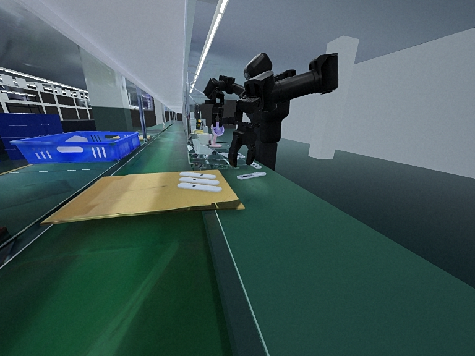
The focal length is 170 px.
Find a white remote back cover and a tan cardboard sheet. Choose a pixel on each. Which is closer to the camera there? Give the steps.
White remote back cover: at (200, 180), depth ~ 62.8 cm
Tan cardboard sheet: at (163, 196), depth ~ 50.0 cm
Comparison: 50.0 < 62.8
Answer: tan cardboard sheet
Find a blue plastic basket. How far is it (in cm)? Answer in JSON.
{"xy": [30, 147], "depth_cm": 75.9}
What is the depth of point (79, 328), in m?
0.222
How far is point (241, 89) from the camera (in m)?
1.384
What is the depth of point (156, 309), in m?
0.248
